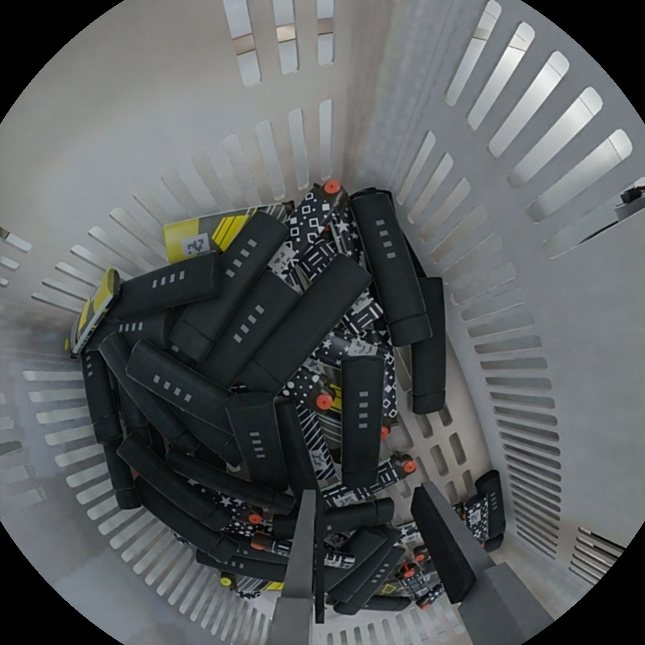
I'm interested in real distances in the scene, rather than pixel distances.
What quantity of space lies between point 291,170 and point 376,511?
0.209 m

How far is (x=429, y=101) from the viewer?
7.7 cm

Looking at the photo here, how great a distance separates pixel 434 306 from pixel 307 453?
106 mm

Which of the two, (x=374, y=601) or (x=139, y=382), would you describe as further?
(x=374, y=601)

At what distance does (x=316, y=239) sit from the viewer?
13.2cm

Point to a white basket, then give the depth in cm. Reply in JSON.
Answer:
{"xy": [138, 91], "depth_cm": 4.7}

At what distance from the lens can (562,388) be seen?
0.080 meters

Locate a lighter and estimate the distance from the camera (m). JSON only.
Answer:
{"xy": [356, 451], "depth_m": 0.128}

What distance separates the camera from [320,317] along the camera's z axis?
0.393ft

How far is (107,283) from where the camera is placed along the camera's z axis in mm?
102

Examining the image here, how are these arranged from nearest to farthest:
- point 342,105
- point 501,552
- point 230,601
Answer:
point 342,105, point 230,601, point 501,552

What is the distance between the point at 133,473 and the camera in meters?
0.128

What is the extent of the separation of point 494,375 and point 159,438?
208 mm

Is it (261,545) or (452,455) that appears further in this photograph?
(452,455)

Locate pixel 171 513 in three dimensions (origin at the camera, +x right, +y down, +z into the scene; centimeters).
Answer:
(-9.5, 12.0, 11.3)

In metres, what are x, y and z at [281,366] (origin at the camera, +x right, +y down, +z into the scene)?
(-0.019, 0.020, 0.119)

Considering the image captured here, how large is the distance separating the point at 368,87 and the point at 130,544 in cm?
28.7

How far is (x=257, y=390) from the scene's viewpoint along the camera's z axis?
11.9cm

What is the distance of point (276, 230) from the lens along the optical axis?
4.74 inches
